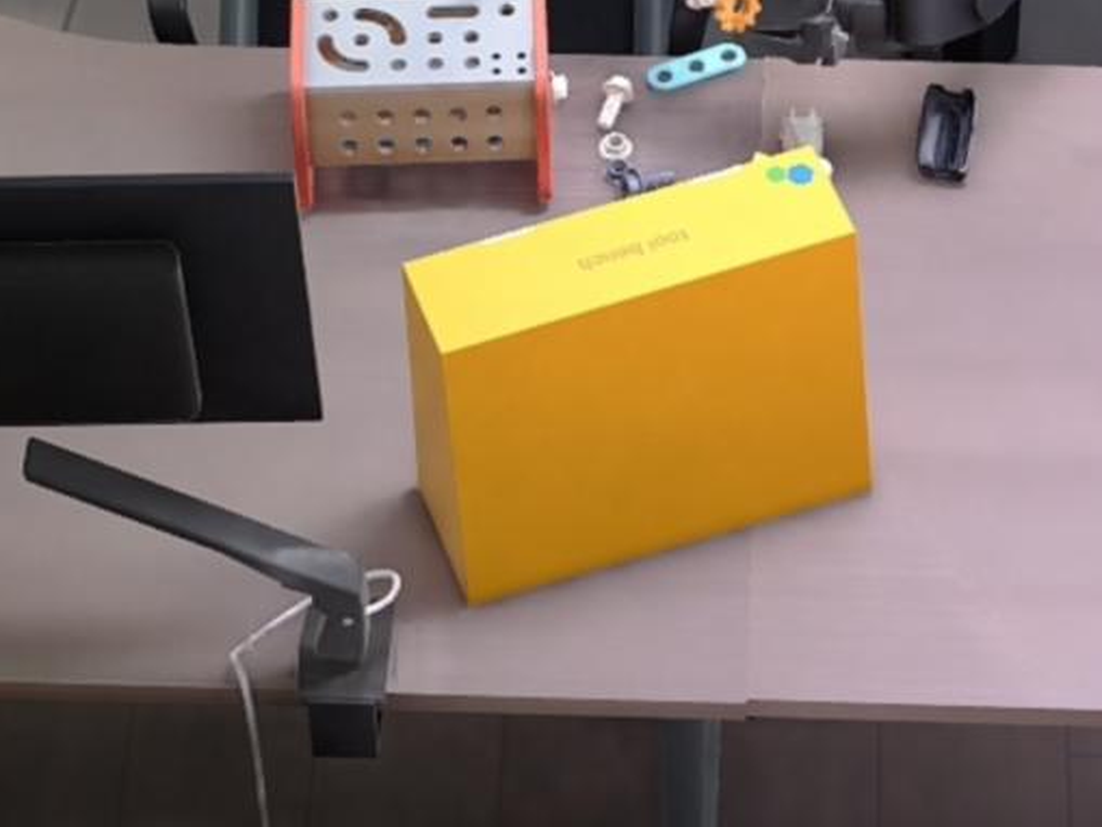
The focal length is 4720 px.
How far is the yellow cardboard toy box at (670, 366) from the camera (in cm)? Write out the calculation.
Physical size ≈ 41.1 cm
Edges: (416, 440), (861, 311)
Apparent size = √((861 − 416)² + (440 − 311)²) = 463 px
Depth = focal length × physical size ÷ apparent size = 4720 × 41.1 ÷ 463 = 419.0 cm
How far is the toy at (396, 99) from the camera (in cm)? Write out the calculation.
Physical size ≈ 24.3 cm
Edges: (290, 103), (547, 94)
Apparent size = √((547 − 290)² + (103 − 94)²) = 257 px
Depth = focal length × physical size ÷ apparent size = 4720 × 24.3 ÷ 257 = 446.3 cm
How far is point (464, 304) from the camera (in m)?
4.063
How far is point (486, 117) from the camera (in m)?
4.480
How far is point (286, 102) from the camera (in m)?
4.652
